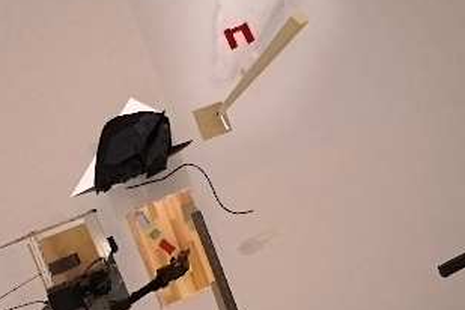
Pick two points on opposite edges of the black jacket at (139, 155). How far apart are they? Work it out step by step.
Actual span: about 27.3 cm
Edges: (126, 114), (147, 178)
Span in the image = sqrt((147 - 126)^2 + (178 - 114)^2) = 67 px
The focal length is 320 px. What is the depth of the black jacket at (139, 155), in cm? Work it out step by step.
Depth = focal length * actual span / span in the image = 320 * 27.3 / 67 = 130.4 cm
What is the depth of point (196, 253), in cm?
129.7
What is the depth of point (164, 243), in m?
1.245
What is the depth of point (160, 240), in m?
1.271
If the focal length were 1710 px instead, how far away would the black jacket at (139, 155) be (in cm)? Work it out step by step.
Depth = focal length * actual span / span in the image = 1710 * 27.3 / 67 = 696.8 cm
